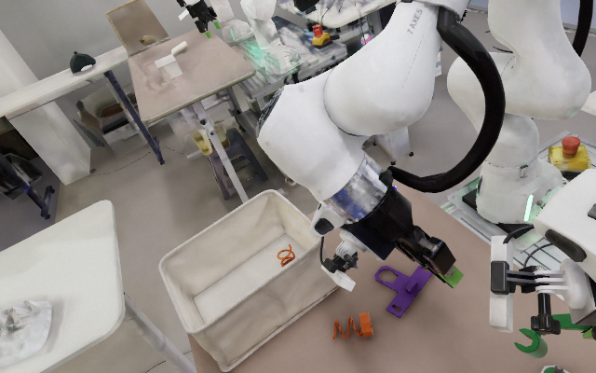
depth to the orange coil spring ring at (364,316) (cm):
68
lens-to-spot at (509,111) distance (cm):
76
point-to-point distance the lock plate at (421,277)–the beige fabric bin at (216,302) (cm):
42
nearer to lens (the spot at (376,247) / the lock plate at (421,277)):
spot at (376,247)
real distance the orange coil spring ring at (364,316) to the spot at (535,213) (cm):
51
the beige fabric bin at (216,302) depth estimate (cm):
84
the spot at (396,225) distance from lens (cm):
50
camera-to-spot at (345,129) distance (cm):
47
